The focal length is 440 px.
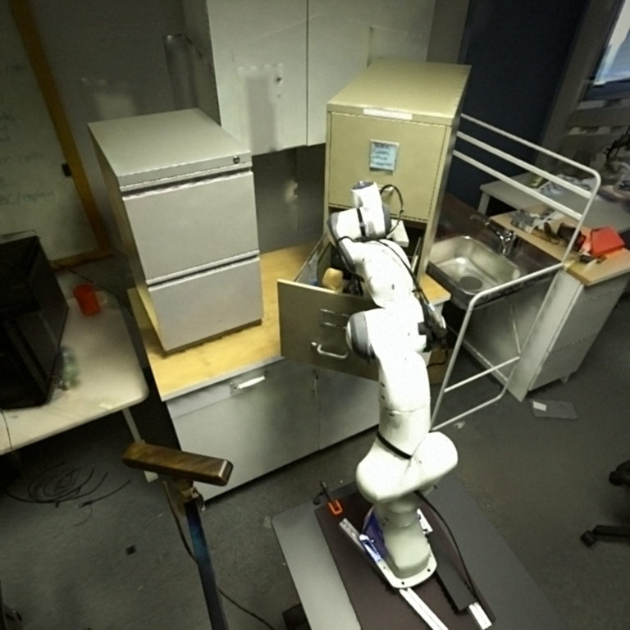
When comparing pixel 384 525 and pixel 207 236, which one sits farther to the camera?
pixel 207 236

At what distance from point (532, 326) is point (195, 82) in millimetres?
1937

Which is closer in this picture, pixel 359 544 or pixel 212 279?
pixel 359 544

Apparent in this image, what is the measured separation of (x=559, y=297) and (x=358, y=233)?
1.44 m

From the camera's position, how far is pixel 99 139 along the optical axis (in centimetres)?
134.5

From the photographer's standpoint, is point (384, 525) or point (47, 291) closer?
point (384, 525)

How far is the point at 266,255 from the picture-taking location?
83.34 inches

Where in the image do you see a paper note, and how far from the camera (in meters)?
(385,162), 1.408 meters

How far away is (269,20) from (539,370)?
210.4 cm

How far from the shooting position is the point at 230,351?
1.63m

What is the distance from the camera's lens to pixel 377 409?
225.2cm

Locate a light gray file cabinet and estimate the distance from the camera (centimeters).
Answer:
(183, 285), 144.1 centimeters

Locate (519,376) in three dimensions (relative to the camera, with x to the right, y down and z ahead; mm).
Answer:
(1181, 357, 2565)

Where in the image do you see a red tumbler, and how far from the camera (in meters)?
(88, 301), 1.996 meters

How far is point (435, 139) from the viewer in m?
1.32

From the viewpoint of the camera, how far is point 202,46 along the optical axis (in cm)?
162.7

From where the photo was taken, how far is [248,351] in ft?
5.35

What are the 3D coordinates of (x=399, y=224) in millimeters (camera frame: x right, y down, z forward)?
(267, -286, 1400)

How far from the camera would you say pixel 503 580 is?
1.21 meters

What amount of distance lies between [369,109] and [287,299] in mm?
622
